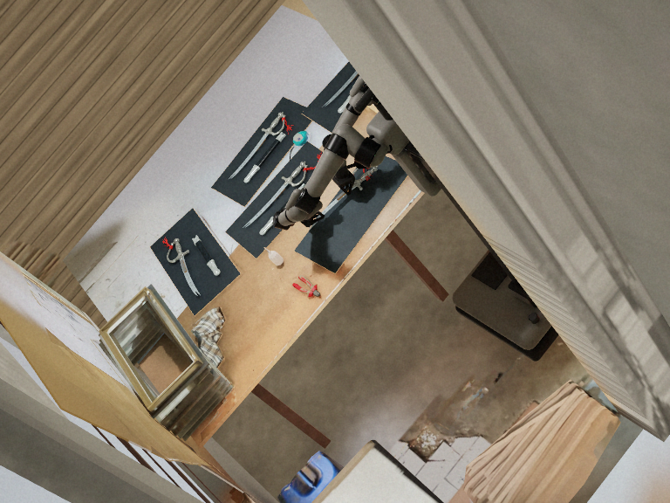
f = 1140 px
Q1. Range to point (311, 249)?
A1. about 451 cm

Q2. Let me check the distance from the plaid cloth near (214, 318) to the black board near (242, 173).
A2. about 73 cm

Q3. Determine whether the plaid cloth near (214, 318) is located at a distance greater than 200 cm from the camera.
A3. yes

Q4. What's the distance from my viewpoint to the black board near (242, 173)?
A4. about 495 cm

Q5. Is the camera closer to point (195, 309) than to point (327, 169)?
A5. no

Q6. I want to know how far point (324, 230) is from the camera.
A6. about 453 cm

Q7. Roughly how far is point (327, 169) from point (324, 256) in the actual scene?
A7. about 54 cm

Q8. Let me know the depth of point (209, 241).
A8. about 483 cm

